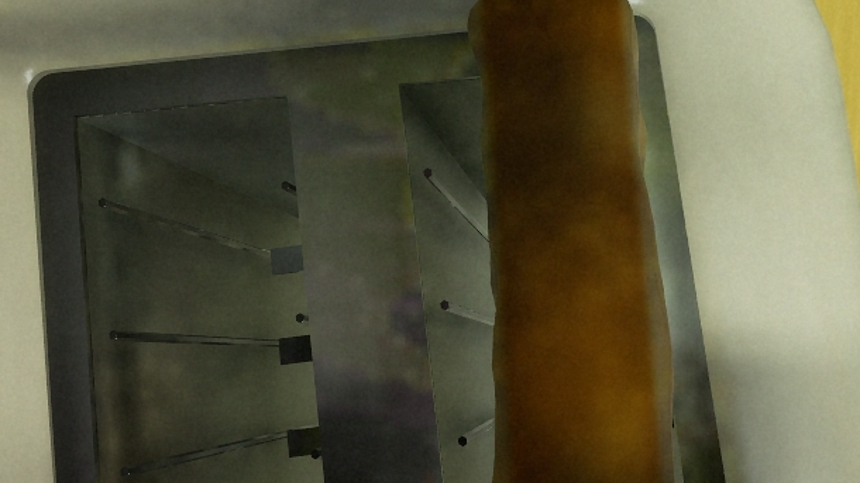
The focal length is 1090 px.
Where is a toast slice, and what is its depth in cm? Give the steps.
Location: (563, 421)
Edge pixels: (490, 256), (656, 247)
Apparent size = √((656 − 490)² + (256 − 247)²) = 166 px
Real size ≈ 1.6 cm
Distance from the camera = focal length × real size / apparent size = 1090 × 1.6 / 166 = 10.5 cm
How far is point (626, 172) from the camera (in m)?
0.104
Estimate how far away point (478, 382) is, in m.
0.188
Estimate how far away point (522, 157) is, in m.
0.105
